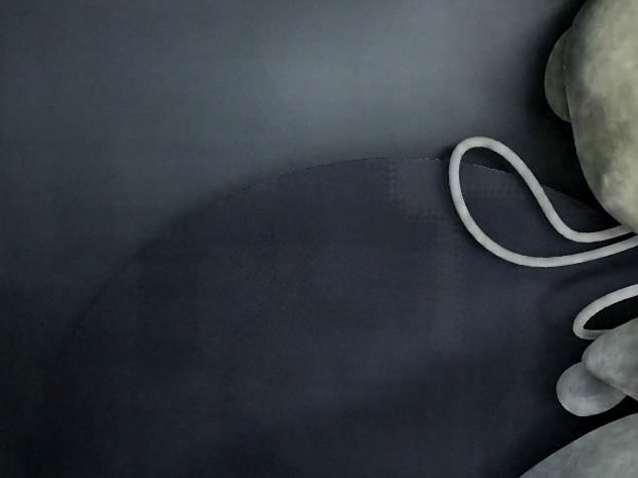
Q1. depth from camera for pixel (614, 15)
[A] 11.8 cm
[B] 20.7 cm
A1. A

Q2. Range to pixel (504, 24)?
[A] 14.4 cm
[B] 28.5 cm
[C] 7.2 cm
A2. A

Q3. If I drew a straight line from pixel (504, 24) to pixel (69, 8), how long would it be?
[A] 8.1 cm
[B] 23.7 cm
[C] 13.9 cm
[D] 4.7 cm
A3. A

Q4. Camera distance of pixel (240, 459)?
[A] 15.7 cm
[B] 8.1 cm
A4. A

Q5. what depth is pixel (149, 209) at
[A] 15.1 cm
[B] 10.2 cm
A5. A

